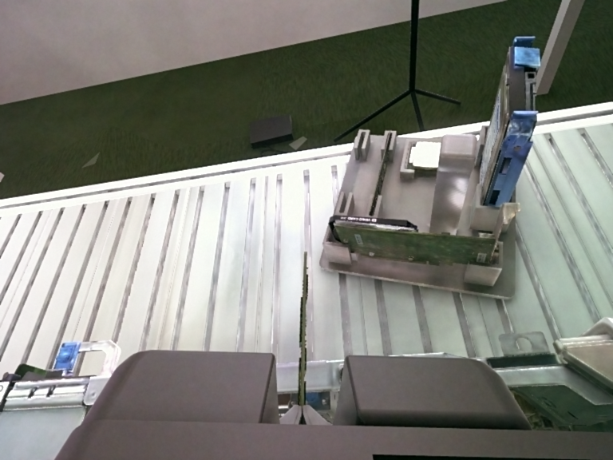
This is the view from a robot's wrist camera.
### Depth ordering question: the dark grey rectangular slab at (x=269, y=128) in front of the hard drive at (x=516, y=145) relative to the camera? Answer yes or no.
No.

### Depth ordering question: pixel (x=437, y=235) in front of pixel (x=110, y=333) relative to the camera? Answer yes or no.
Yes.

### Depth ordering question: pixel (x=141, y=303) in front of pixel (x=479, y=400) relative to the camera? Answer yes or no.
No.

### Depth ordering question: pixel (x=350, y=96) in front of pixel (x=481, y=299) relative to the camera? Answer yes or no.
No.

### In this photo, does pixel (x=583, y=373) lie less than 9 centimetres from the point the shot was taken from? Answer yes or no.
No.

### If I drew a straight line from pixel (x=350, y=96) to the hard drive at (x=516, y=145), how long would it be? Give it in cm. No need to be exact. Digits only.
167

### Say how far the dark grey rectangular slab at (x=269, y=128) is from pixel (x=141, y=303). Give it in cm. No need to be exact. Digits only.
146

